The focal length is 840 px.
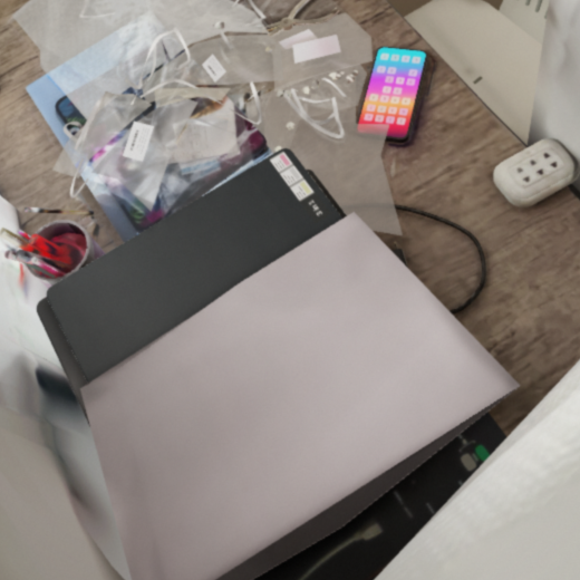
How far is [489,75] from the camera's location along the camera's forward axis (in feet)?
4.746

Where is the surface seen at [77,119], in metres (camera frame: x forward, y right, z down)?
(1.165, -0.295, -0.236)

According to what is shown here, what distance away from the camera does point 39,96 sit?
120.0 centimetres

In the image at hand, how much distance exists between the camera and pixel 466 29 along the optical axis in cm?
149.1

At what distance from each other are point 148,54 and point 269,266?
0.430 meters

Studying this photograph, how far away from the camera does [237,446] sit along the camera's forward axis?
0.772 metres

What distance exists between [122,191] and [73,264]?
0.144 m

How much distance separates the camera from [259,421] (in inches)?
30.74

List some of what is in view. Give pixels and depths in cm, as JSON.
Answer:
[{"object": "white power strip", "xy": [547, 156], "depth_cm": 101.7}, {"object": "translucent plastic packaging", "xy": [86, 68], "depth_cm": 118.3}, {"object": "smartphone", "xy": [402, 73], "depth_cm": 112.7}]

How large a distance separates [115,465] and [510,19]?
1.134 meters

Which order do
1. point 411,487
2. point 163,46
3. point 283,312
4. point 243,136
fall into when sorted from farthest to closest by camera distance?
point 163,46 > point 243,136 > point 283,312 > point 411,487

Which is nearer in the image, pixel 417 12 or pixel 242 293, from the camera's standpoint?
pixel 242 293

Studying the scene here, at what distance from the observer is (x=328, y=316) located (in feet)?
2.684

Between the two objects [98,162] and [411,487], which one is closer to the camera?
[411,487]

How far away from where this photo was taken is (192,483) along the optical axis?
2.502ft

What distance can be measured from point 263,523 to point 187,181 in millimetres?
515

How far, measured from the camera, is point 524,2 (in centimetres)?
147.0

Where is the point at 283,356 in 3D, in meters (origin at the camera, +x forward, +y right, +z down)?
(0.808, -0.006, 0.064)
